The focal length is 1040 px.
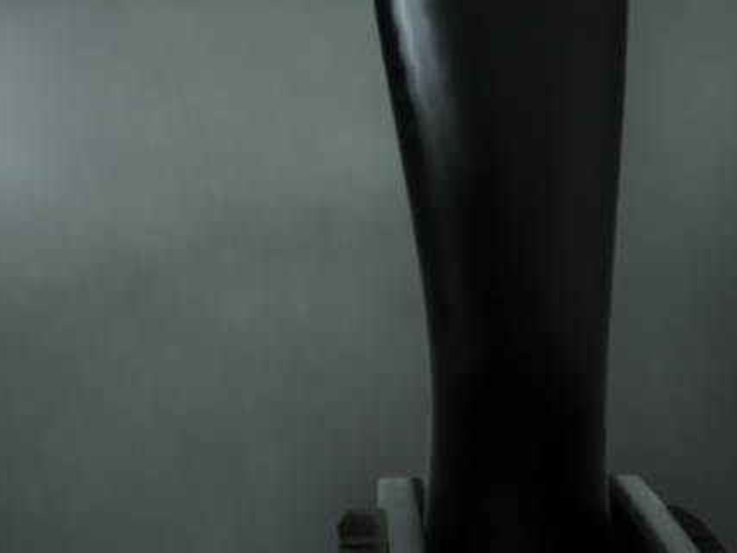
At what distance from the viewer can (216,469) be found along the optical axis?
20.6 centimetres

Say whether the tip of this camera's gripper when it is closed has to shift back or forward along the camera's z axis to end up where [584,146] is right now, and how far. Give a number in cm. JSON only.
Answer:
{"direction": "back", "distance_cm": 4.2}

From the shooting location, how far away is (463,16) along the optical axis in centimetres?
12.3

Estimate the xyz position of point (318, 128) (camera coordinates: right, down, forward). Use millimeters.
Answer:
(-10, -29, 207)

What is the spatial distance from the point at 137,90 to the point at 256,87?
0.02 metres

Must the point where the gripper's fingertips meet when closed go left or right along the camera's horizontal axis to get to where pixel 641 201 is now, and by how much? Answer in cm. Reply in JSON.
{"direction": "right", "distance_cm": 3.6}

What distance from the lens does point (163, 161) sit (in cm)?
20.2

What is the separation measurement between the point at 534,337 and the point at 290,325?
3.43 inches

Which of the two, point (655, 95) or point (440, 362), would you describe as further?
point (655, 95)

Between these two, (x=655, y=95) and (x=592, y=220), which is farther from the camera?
(x=655, y=95)

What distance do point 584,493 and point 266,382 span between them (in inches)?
3.36

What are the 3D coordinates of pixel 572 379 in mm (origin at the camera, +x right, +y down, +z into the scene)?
(26, 13, 130)

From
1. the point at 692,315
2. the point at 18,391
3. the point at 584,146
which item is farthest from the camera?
the point at 692,315

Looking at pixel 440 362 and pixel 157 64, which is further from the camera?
pixel 157 64

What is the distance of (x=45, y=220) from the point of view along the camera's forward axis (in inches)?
7.83

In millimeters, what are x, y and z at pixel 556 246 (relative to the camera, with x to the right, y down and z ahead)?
(23, -4, 126)

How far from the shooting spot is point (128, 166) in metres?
0.20

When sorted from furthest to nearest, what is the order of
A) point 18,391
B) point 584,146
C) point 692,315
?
point 692,315
point 18,391
point 584,146

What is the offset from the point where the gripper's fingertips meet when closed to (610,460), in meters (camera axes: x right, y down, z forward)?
(0.029, -0.003, 0.050)

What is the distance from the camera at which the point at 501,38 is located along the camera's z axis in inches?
4.87

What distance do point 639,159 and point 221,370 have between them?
97 mm

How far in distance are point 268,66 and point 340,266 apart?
4.2 cm

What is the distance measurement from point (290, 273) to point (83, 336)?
4.2 cm

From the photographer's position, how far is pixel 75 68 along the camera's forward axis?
199 mm

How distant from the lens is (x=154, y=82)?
201 mm

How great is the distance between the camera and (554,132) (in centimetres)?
12.5

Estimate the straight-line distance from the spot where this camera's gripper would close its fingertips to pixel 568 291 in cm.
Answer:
5.7
